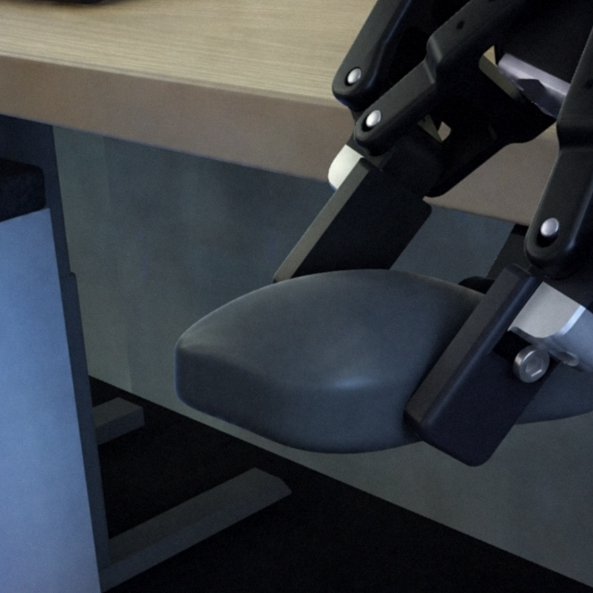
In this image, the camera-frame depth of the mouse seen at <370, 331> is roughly 25.3cm.
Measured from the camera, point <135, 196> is 189.1cm away.
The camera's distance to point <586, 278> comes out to 24.0cm.
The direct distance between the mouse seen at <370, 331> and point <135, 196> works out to 166.3cm.
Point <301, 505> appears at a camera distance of 168.2cm.
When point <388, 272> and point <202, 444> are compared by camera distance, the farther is point <202, 444>.
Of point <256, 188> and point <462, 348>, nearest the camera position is point <462, 348>.
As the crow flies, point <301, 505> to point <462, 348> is 145.6cm.
